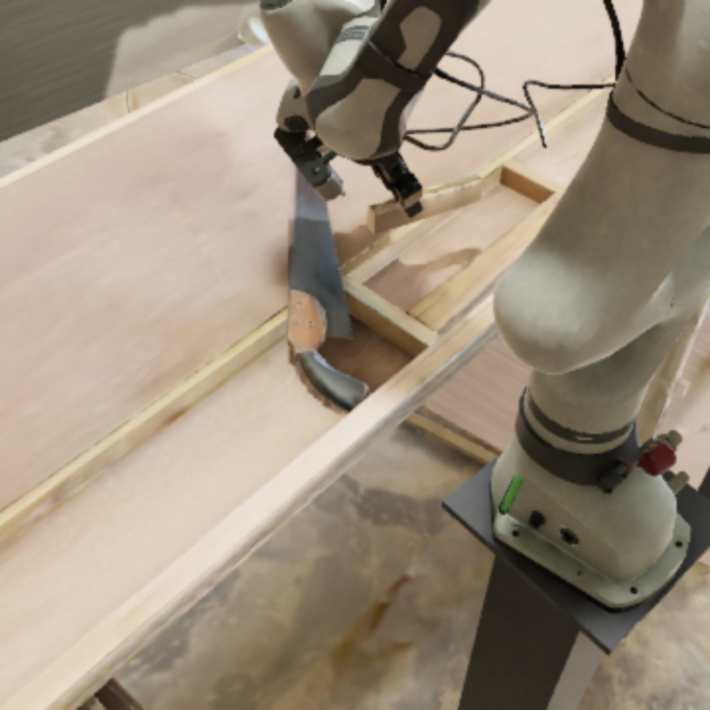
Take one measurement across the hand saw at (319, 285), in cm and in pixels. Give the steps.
Physical size ≈ 7.7 cm
Edge pixels: (288, 293), (343, 280)
Size in pixels = √((343 - 288)² + (293 - 280)²) = 57 px
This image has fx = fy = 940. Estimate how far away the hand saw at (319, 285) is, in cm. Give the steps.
Depth = focal length × physical size / size in pixels = 940 × 7.7 / 57 = 127.0 cm
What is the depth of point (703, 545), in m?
1.028
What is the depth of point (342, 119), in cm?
86.8
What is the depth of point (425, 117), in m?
1.510
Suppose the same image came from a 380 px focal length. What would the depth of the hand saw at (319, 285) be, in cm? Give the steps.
Depth = focal length × physical size / size in pixels = 380 × 7.7 / 57 = 51.3 cm
